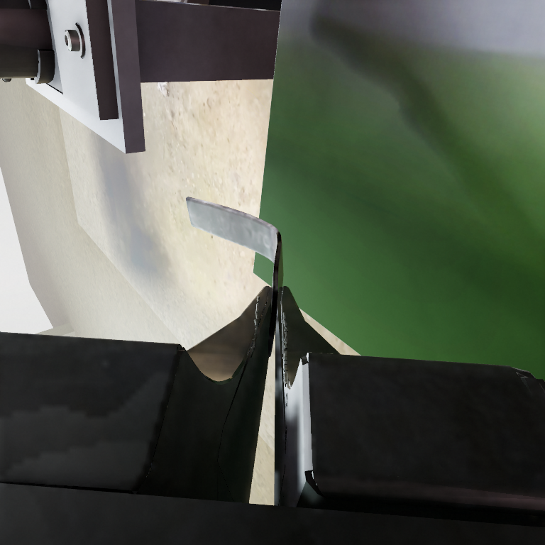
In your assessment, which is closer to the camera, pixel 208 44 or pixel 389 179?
pixel 389 179

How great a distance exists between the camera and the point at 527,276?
16.9 centimetres

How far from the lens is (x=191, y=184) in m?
0.965

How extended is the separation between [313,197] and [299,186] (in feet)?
0.043

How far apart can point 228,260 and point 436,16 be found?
0.776m

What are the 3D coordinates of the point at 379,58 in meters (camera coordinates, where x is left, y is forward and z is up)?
(-0.048, 0.195, 0.095)

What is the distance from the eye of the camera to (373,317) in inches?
9.37

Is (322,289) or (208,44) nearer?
(322,289)

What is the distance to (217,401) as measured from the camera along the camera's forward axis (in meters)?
0.055

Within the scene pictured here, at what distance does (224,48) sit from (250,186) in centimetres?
43.8

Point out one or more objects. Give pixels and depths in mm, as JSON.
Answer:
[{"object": "grey strip", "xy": [208, 214], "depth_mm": 194}]

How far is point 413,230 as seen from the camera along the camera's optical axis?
0.668 feet

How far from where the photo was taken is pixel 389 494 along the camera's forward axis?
0.094 ft

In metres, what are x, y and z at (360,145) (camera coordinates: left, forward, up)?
(-0.043, 0.215, 0.063)

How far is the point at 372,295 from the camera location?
234 millimetres

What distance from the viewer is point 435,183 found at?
0.189m

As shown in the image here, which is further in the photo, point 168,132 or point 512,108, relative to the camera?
point 168,132
